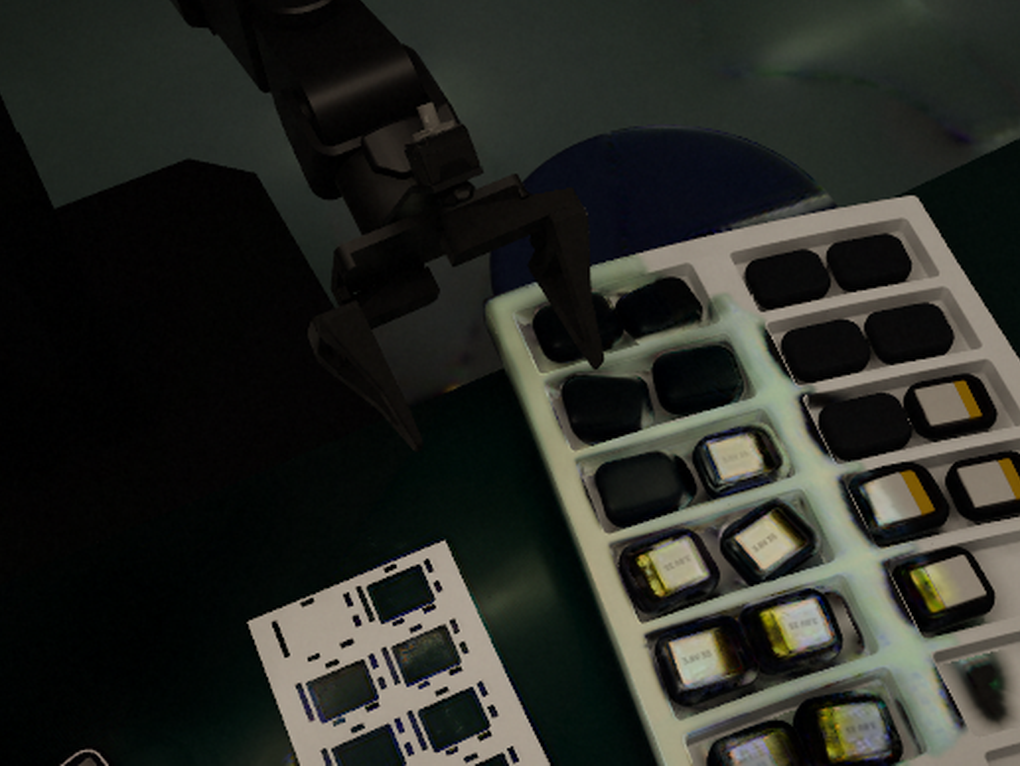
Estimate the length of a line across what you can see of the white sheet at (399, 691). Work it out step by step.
Physical size: about 11.5 cm
Opposite edges: (290, 737), (495, 653)
Apparent size = sqrt((495 - 290)^2 + (737 - 653)^2) = 222 px
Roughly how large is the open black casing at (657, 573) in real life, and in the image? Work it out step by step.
Physical size: about 5.0 cm
Opposite edges: (625, 587), (709, 553)
Apparent size = sqrt((709 - 625)^2 + (587 - 553)^2) = 91 px
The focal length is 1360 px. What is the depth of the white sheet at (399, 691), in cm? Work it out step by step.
Depth = focal length * physical size / apparent size = 1360 * 11.5 / 222 = 70.5 cm
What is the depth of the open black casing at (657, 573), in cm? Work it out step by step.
Depth = focal length * physical size / apparent size = 1360 * 5.0 / 91 = 74.7 cm
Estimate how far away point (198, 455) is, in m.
1.379
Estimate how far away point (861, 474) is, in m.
0.767
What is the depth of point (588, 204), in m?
1.288
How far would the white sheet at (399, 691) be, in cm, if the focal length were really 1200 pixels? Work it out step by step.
Depth = focal length * physical size / apparent size = 1200 * 11.5 / 222 = 62.2 cm
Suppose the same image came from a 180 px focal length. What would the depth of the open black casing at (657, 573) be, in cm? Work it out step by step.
Depth = focal length * physical size / apparent size = 180 * 5.0 / 91 = 9.9 cm
